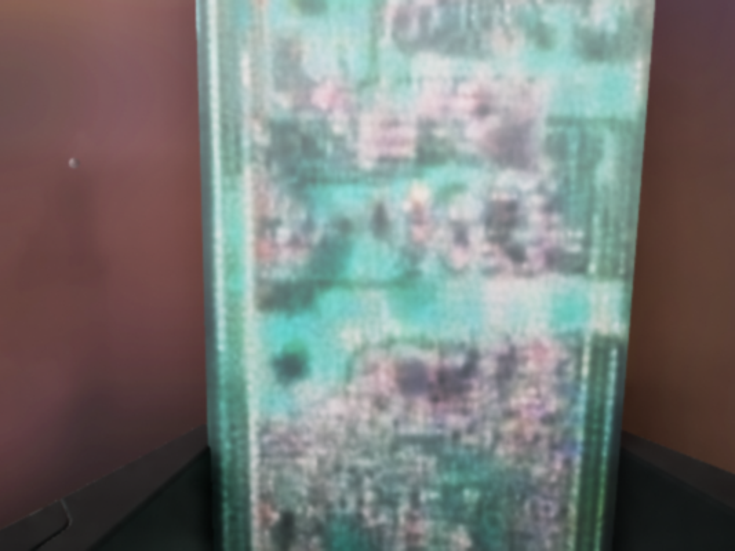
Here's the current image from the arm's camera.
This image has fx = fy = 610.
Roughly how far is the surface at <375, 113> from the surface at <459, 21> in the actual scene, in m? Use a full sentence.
Going straight from the surface at <375, 113> to the surface at <459, 21> covers 0.017 metres.
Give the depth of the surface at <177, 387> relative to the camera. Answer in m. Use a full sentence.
Relative to the camera, the surface at <177, 387> sits at a depth of 0.131 metres.
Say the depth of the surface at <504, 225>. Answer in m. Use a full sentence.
The scene depth at the surface at <504, 225> is 0.086 metres.
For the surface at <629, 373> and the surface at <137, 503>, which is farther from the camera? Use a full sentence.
Of the surface at <629, 373> and the surface at <137, 503>, the one with the larger depth is the surface at <629, 373>.
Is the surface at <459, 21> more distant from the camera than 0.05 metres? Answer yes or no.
Yes
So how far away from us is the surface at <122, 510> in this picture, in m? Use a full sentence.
The z-distance from the camera to the surface at <122, 510> is 0.068 metres.
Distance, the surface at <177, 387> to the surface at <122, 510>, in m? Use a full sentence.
The distance from the surface at <177, 387> to the surface at <122, 510> is 0.065 metres.
